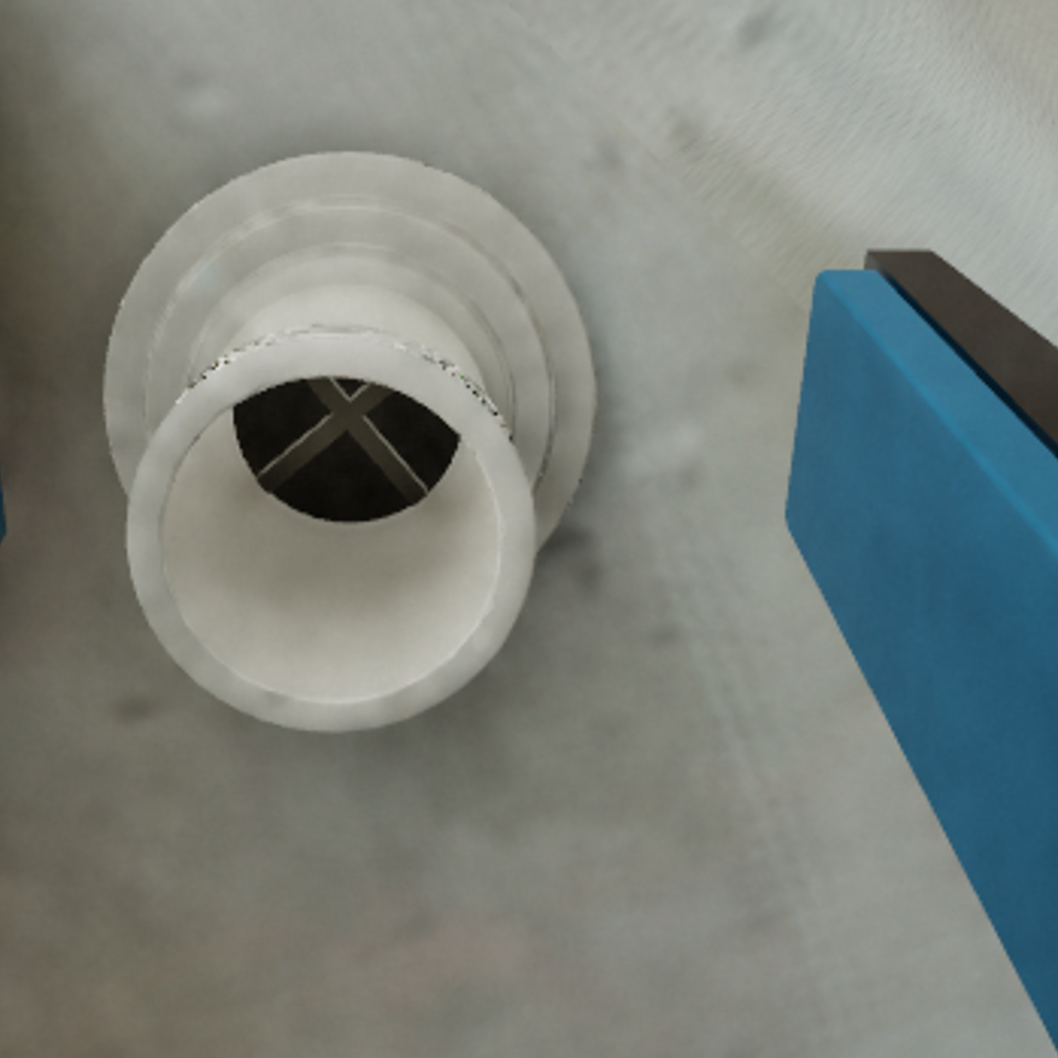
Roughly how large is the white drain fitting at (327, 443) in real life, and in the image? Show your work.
Actual size ~ 5.0 cm
Opposite edges: (118, 478), (596, 399)
Size in pixels = sqrt((596 - 118)**2 + (478 - 399)**2) = 484 px
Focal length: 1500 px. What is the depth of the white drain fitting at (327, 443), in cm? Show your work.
Depth = focal length * actual size / size in pixels = 1500 * 5.0 / 484 = 15.5 cm
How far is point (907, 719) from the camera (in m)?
0.07
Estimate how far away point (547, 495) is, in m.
0.15
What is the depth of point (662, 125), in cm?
14.9
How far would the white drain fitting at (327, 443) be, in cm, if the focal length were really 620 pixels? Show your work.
Depth = focal length * actual size / size in pixels = 620 * 5.0 / 484 = 6.4 cm
